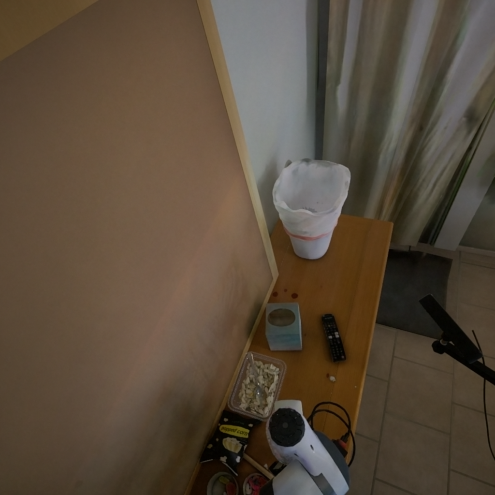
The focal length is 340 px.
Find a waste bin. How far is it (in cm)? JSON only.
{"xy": [308, 207], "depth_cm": 145.3}
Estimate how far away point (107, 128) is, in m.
0.503
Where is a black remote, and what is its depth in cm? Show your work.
Location: (329, 327)
Opposite edges: (327, 313), (340, 361)
Apparent span = sqrt((340 - 327)^2 + (361 - 313)^2) = 50 px
Physical span: about 17.3 cm
Depth = focal length * physical span / apparent span = 340 * 17.3 / 50 = 117.6 cm
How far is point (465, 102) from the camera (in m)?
1.595
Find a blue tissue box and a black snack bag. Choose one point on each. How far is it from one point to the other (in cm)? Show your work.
Blue tissue box: pixel (282, 327), depth: about 110.2 cm
Black snack bag: pixel (227, 444), depth: about 97.9 cm
Gap in the image plane: about 34.7 cm
Depth gap = 110.2 - 97.9 = 12.3 cm
Straight-line distance = sqrt(gap in the image plane^2 + depth gap^2) = sqrt(34.7^2 + 12.3^2) = 36.8 cm
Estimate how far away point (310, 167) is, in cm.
132.4
